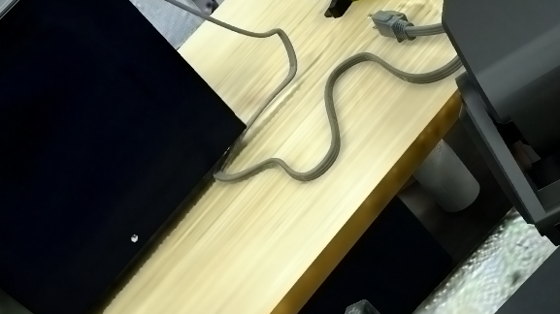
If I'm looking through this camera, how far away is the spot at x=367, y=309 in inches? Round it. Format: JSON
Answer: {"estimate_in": 17}
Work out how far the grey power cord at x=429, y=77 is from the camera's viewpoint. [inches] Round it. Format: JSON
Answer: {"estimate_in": 24}
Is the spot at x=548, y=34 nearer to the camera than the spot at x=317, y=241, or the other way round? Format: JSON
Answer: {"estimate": "spot at x=548, y=34"}
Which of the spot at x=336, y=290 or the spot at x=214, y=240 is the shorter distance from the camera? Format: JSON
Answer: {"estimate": "spot at x=214, y=240"}
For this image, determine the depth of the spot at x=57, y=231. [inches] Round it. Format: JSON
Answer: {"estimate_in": 26}
